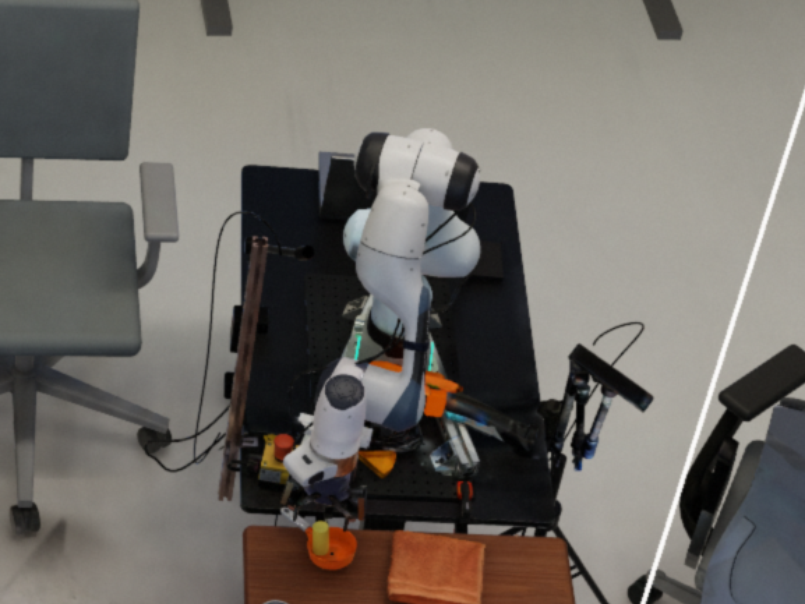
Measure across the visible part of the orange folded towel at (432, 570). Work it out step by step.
Real size ≈ 16.9 cm
Edges: (390, 565), (482, 576)
Size in the image = √((482 - 390)² + (576 - 565)²) = 93 px
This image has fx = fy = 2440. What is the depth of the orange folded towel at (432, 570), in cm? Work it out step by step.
Depth = focal length · real size / size in the image = 2440 · 16.9 / 93 = 443.4 cm
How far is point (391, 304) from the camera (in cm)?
420.2
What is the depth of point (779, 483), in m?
4.57
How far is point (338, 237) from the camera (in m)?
5.15
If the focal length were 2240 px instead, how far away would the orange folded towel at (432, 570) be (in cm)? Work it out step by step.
Depth = focal length · real size / size in the image = 2240 · 16.9 / 93 = 407.1 cm
